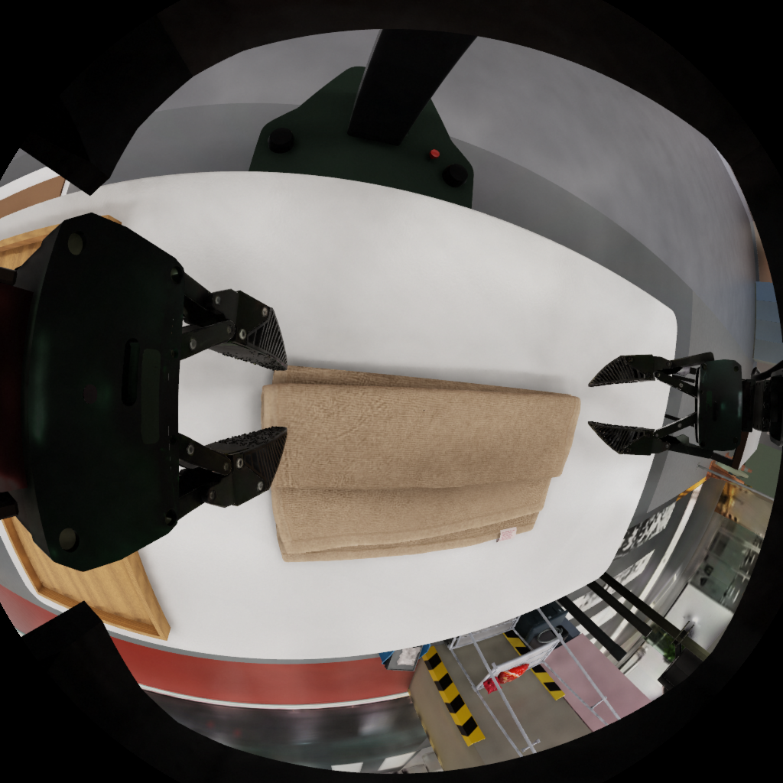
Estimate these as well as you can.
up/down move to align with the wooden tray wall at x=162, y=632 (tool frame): 30.5 centimetres down
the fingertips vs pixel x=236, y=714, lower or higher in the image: higher
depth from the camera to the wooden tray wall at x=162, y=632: 22.6 centimetres
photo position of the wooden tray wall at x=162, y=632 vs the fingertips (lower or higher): lower
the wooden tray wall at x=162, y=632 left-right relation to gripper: left
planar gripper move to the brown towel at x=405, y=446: 8.3 centimetres right, 4.0 centimetres down
